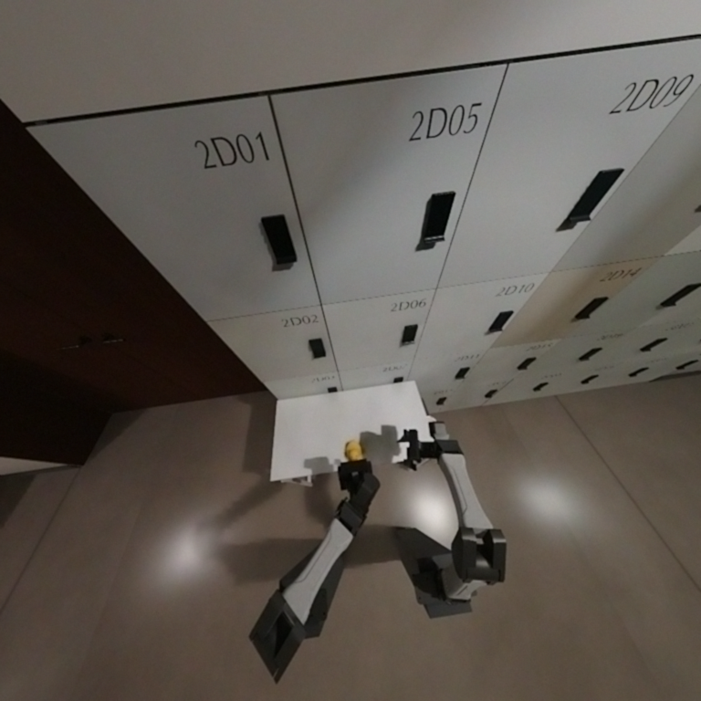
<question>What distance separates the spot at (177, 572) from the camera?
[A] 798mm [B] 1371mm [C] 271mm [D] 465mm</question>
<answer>B</answer>
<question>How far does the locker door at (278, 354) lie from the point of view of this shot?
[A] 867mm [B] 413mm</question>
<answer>A</answer>
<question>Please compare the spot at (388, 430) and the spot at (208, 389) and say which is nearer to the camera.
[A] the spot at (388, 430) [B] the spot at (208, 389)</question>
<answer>A</answer>
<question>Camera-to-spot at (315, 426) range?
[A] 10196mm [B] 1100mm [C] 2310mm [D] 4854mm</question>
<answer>B</answer>
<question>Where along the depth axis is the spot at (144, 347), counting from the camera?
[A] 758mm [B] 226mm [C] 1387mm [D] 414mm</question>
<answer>C</answer>
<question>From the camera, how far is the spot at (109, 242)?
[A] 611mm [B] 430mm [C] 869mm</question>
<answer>C</answer>
